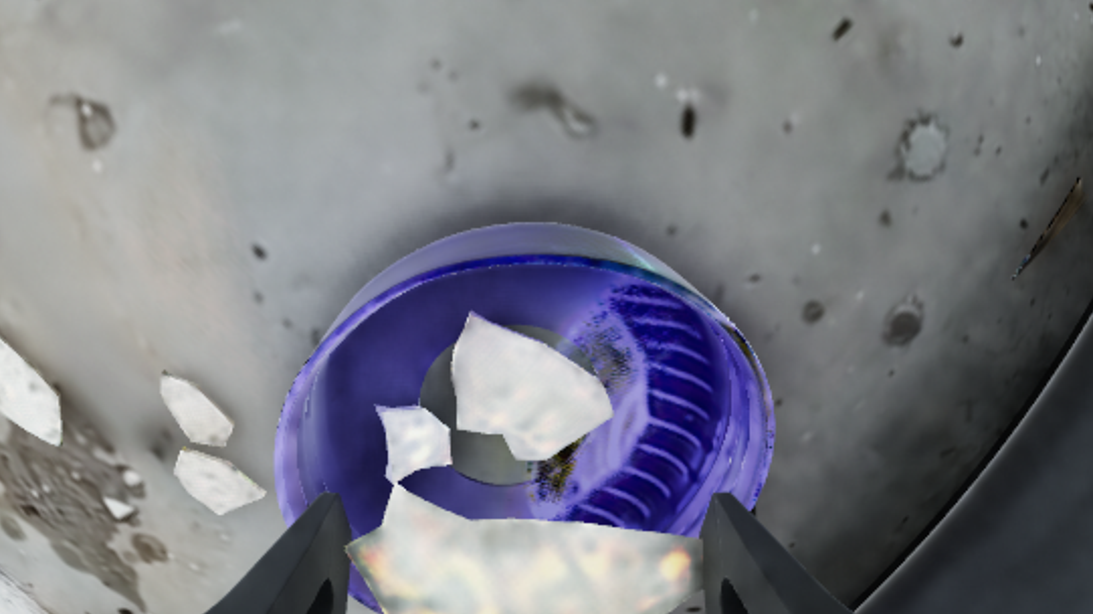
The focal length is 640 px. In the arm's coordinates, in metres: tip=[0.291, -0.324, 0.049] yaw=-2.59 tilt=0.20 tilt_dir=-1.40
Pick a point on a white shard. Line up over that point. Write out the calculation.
White shard: pixel (550, 402)
Going straight down, the gripper lands at: (511, 397)
Offset right in the image ≈ 0.009 m
Offset up in the image ≈ -0.002 m
Image right, in the arm's axes = (cos(yaw), sin(yaw)) = (cos(-2.59), sin(-2.59)) = (-0.852, -0.524)
Image up, in the arm's axes = (-sin(yaw), cos(yaw)) = (0.524, -0.852)
Move = offset right × image right + offset up × image up = 0.009 × (-0.852, -0.524) + (-0.002) × (0.524, -0.852) = (-0.009, -0.003) m
Goal = tip + move = (0.291, -0.324) + (-0.009, -0.003) = (0.282, -0.327) m
Distance to move = √((-0.009)² + (-0.003)²) = 0.009 m
Lined up before moving (within 0.02 m)? 0.009 < 0.02, so yes
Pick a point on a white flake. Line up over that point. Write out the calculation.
White flake: pixel (229, 493)
Going straight down, the gripper lands at: (511, 397)
Offset right in the image ≈ -0.079 m
Offset up in the image ≈ -0.035 m
Image right, in the arm's axes = (cos(yaw), sin(yaw)) = (cos(-2.59), sin(-2.59)) = (-0.852, -0.524)
Image up, in the arm's axes = (-sin(yaw), cos(yaw)) = (0.524, -0.852)
Move = offset right × image right + offset up × image up = -0.079 × (-0.852, -0.524) + (-0.035) × (0.524, -0.852) = (0.049, 0.071) m
Goal = tip + move = (0.291, -0.324) + (0.049, 0.071) = (0.340, -0.253) m
Distance to move = √(0.049² + 0.071²) = 0.086 m
Lined up before moving (within 0.02 m)? 0.086 ≥ 0.02, so no
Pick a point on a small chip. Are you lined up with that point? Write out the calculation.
Small chip: pixel (417, 443)
Going straight down, the gripper lands at: (511, 397)
Offset right in the image ≈ -0.022 m
Offset up in the image ≈ -0.010 m
Image right, in the arm's axes = (cos(yaw), sin(yaw)) = (cos(-2.59), sin(-2.59)) = (-0.852, -0.524)
Image up, in the arm's axes = (-sin(yaw), cos(yaw)) = (0.524, -0.852)
Move = offset right × image right + offset up × image up = -0.022 × (-0.852, -0.524) + (-0.010) × (0.524, -0.852) = (0.014, 0.020) m
Goal = tip + move = (0.291, -0.324) + (0.014, 0.020) = (0.305, -0.304) m
Distance to move = √(0.014² + 0.020²) = 0.024 m
Lined up (within 0.02 m)? 0.024 ≥ 0.02, so no
